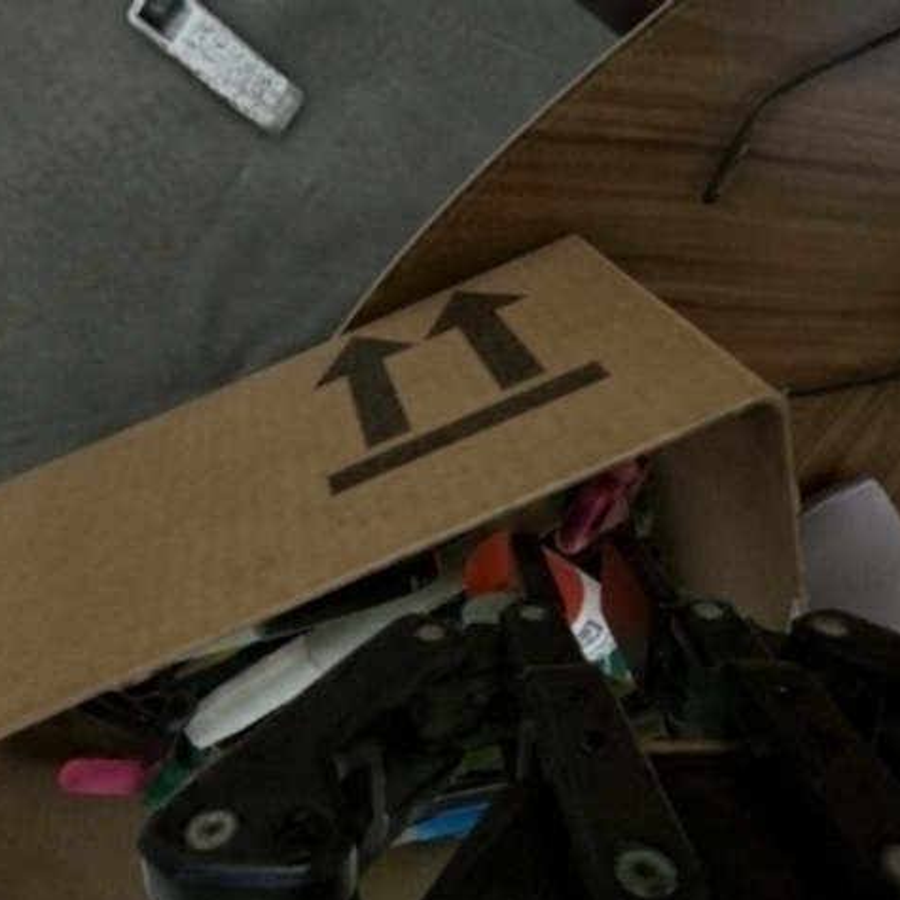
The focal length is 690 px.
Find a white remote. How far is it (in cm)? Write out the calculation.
Position in the image: (239, 86)
Edges: (199, 78), (235, 34)
Size in the image = √((235 − 199)² + (78 − 34)²) = 57 px
Actual size ≈ 4.6 cm
Distance from the camera = focal length × actual size / size in the image = 690 × 4.6 / 57 = 55.7 cm
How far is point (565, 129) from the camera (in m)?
0.204
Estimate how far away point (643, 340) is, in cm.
16.1
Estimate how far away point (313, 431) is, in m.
0.179
